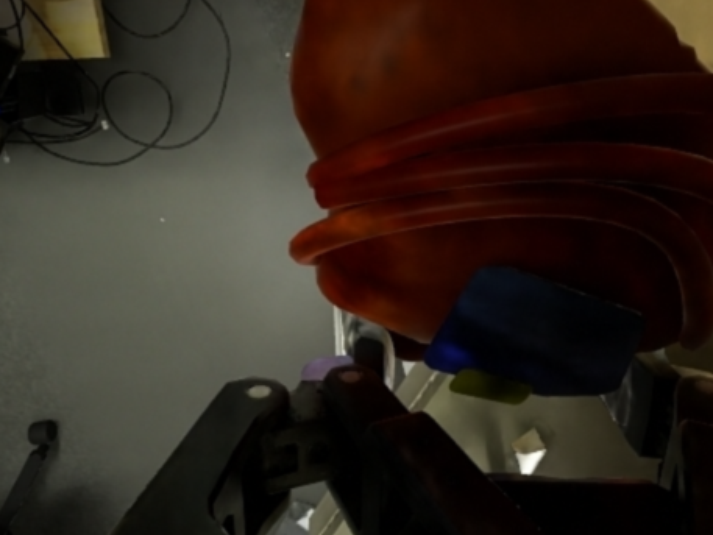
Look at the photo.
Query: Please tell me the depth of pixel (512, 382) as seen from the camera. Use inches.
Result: about 4.8in
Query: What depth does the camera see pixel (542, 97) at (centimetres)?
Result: about 8.0cm
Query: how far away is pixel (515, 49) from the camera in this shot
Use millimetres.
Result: about 85mm
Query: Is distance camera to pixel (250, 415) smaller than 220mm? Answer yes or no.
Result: yes
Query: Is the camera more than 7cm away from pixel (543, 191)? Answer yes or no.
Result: yes
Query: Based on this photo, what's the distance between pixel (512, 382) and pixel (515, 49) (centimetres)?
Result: about 6.9cm
